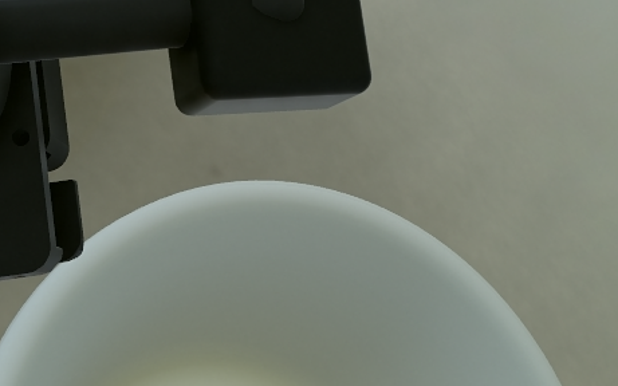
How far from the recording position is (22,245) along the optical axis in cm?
25.2

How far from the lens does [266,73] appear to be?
0.795 feet

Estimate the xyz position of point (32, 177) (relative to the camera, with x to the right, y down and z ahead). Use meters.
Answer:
(-0.063, -0.003, 0.253)

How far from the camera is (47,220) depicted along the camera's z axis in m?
0.252

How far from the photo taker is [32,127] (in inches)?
10.02

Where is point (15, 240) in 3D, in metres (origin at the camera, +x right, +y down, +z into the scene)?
(-0.066, 0.011, 0.252)

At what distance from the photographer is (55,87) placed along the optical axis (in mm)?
280

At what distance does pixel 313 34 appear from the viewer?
24.9 centimetres

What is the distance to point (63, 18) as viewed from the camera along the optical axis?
234mm

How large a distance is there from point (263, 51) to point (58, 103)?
0.065m

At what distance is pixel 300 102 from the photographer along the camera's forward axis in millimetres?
256

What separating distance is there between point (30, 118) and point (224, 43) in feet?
0.166

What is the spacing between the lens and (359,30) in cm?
25.5

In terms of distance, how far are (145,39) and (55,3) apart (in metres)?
0.020

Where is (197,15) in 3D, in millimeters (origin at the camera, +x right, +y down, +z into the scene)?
(-24, -38, 239)
